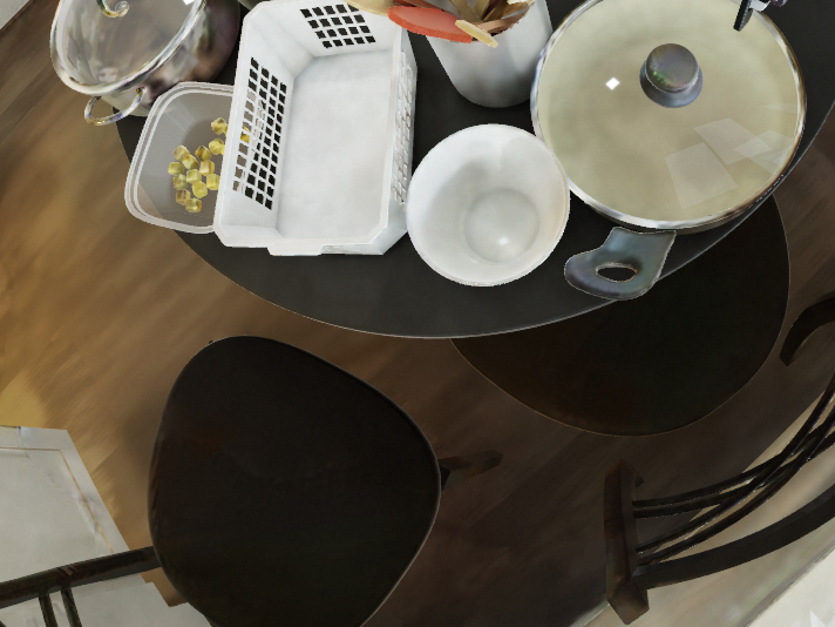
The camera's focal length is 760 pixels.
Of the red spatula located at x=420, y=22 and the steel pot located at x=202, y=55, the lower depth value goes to the red spatula.
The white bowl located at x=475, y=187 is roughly 16 centimeters across.
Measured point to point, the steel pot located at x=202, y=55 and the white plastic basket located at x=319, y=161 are 21 centimeters apart.
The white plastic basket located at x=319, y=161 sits 86 centimeters from the camera.
